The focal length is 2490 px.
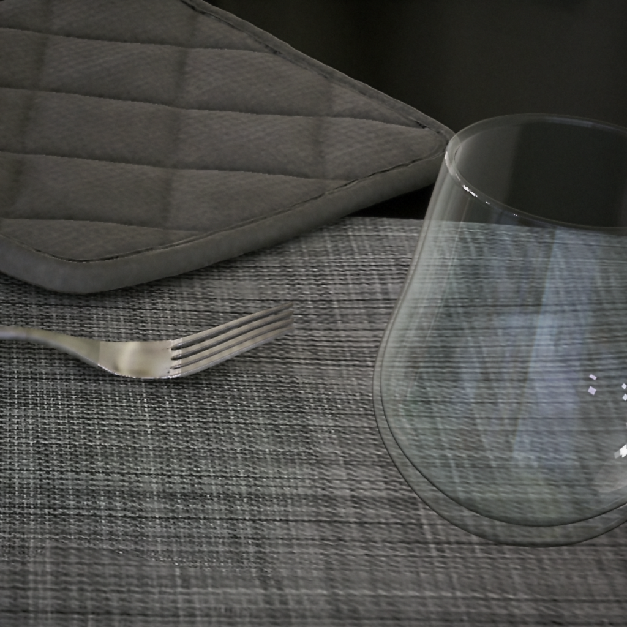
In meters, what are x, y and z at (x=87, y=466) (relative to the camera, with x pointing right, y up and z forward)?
(-0.064, -0.044, 0.710)

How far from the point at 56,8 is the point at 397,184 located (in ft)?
0.590

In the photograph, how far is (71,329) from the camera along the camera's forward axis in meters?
0.777

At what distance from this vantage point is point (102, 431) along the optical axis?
72.7cm

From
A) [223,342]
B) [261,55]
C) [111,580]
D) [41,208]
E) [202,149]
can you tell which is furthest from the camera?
[261,55]

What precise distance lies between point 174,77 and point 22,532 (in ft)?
0.964

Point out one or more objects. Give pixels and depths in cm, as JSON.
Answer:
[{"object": "fork", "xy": [103, 356], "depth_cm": 75.6}]

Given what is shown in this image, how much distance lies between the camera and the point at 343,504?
2.325ft

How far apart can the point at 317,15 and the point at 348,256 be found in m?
0.215

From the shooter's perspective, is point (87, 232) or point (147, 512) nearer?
point (147, 512)

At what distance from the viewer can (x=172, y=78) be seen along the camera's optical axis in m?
0.930

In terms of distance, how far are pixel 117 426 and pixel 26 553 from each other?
0.232 feet

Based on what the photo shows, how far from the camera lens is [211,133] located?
35.04 inches

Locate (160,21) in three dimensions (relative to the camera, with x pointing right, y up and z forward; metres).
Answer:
(-0.060, 0.114, 0.970)

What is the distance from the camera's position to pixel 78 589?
2.162ft

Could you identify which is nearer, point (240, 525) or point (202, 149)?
point (240, 525)

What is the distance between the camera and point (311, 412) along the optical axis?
75.0cm

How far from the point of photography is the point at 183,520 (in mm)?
692
